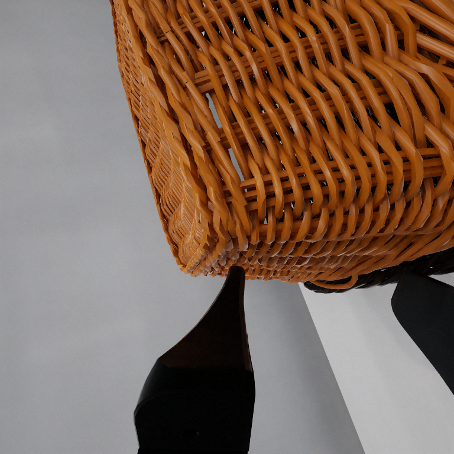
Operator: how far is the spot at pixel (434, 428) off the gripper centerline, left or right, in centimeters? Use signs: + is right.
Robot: +14.7
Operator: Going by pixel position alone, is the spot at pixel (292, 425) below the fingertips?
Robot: yes
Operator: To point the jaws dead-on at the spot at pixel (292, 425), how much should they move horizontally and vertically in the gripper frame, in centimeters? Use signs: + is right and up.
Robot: [+4.1, -29.9]
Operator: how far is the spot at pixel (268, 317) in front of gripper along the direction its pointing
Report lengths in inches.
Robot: 7.2
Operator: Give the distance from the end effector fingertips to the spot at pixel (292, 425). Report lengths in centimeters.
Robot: 31.6
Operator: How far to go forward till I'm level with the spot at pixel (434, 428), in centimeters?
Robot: 3.6
